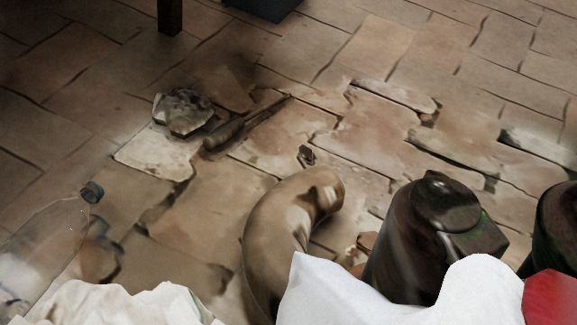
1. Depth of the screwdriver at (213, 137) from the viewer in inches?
~40.0 inches
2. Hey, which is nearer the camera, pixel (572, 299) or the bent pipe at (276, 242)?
pixel (572, 299)
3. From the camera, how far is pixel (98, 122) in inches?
~40.9 inches
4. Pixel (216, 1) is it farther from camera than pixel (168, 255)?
yes
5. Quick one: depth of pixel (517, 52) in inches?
~54.8 inches
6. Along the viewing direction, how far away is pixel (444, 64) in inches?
~51.8 inches
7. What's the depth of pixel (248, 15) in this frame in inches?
~52.5 inches
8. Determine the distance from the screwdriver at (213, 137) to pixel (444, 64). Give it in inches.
~22.4 inches
